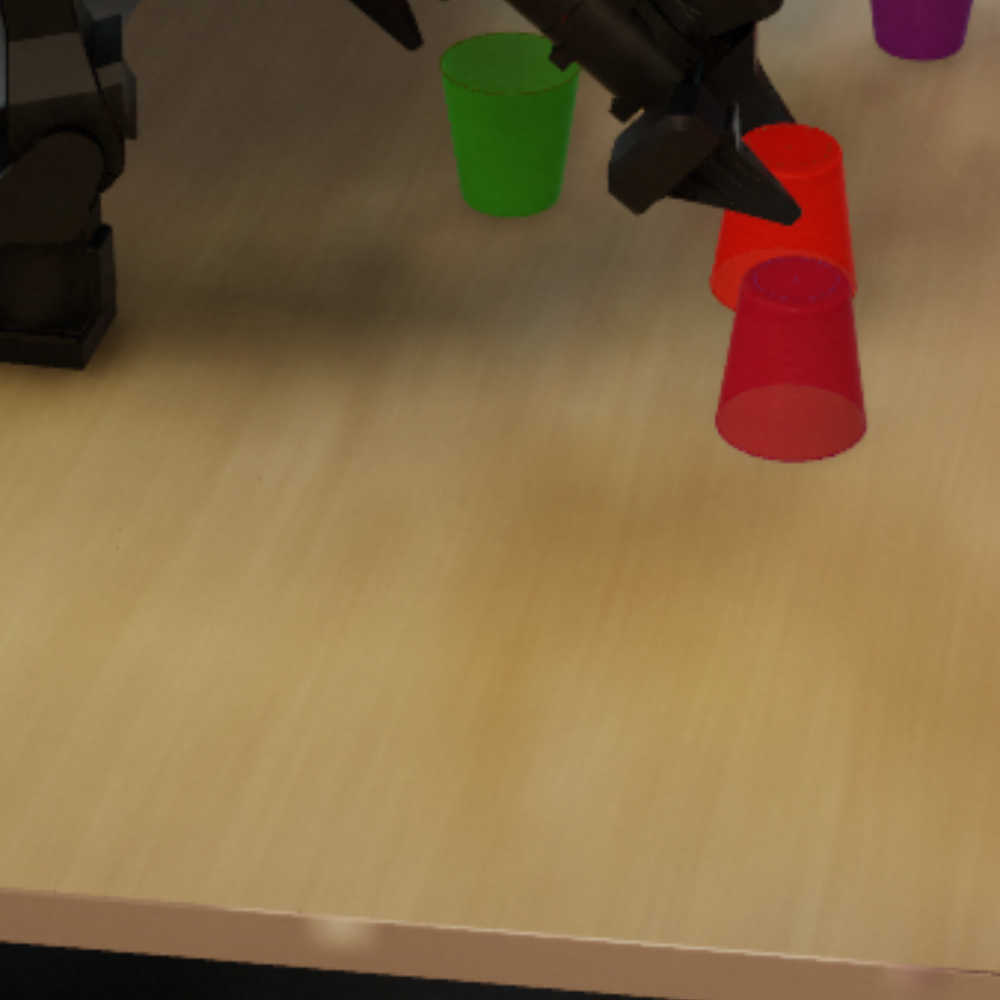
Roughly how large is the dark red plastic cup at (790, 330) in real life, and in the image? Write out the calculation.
Actual size ≈ 10.3 cm
Edges: (790, 255), (790, 462)
Size in the image = 462 - 255 = 207 px
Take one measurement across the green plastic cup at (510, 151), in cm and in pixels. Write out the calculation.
Actual size ≈ 10.3 cm
Edges: (510, 33), (510, 216)
Size in the image = 216 - 33 = 183 px
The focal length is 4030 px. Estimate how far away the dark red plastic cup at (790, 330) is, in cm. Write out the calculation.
Depth = focal length × actual size / size in the image = 4030 × 10.3 / 207 = 200.5 cm
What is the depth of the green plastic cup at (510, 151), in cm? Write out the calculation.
Depth = focal length × actual size / size in the image = 4030 × 10.3 / 183 = 226.8 cm
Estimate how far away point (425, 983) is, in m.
2.753
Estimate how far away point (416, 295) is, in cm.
211.9
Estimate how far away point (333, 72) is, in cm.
234.0
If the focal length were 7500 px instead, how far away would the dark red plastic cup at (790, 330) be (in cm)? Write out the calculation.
Depth = focal length × actual size / size in the image = 7500 × 10.3 / 207 = 373.2 cm
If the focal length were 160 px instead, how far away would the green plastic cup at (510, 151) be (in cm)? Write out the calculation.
Depth = focal length × actual size / size in the image = 160 × 10.3 / 183 = 9.0 cm
